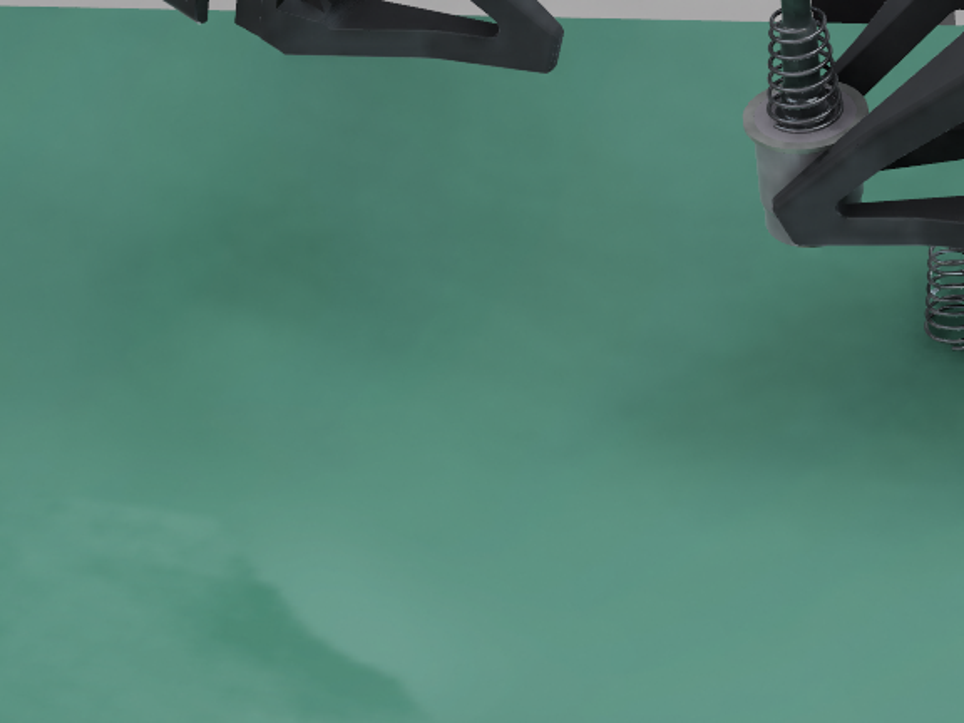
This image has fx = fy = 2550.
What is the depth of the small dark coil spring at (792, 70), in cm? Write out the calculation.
True size ≈ 1.6 cm
Opposite edges: (769, 70), (835, 70)
Size in pixels = 835 - 769 = 66 px
Depth = focal length · true size / size in pixels = 2550 · 1.6 / 66 = 61.8 cm
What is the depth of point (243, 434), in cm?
73.3
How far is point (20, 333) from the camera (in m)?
0.795
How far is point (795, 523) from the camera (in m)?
0.658
